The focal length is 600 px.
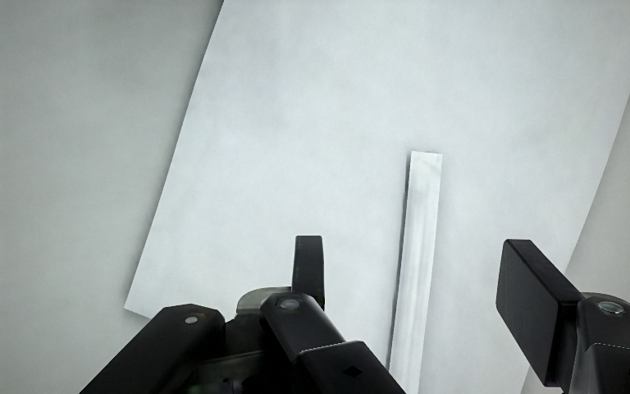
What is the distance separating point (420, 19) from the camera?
0.888ft

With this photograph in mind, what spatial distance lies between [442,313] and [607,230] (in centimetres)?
8.4

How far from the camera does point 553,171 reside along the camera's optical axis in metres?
0.269

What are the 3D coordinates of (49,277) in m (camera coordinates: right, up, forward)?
(-0.119, -0.036, 0.272)

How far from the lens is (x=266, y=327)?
115mm

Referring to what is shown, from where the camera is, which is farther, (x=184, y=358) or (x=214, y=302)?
(x=214, y=302)

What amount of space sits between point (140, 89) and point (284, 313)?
186 millimetres

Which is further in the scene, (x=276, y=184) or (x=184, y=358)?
(x=276, y=184)

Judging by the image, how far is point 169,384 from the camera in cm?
9.7

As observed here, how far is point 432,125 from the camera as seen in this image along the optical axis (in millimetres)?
271

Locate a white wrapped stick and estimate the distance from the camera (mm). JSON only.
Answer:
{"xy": [405, 366], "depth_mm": 266}

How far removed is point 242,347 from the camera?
0.115m

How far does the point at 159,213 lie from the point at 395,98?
117 millimetres

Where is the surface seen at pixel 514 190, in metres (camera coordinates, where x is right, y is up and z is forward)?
(0.089, 0.003, 0.270)

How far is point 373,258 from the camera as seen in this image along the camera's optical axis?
0.271m

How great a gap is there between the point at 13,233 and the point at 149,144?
0.073 metres

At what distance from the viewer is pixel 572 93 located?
0.270 metres
